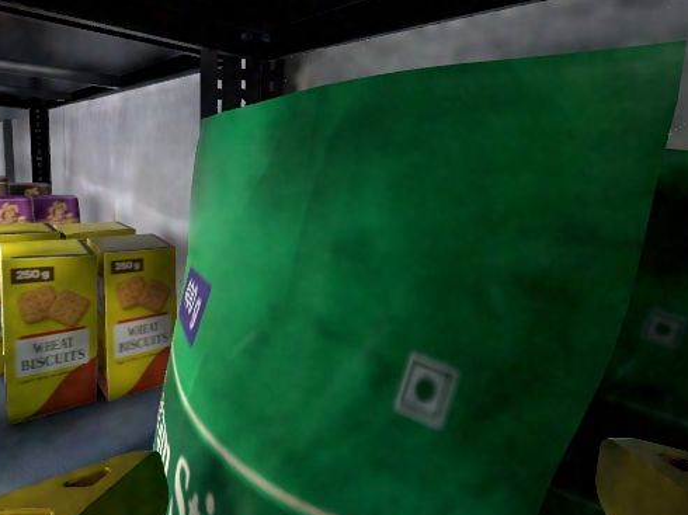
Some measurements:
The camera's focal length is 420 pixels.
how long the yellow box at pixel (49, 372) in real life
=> 18.1 cm.
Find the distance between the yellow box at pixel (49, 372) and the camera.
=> 42.9 cm.
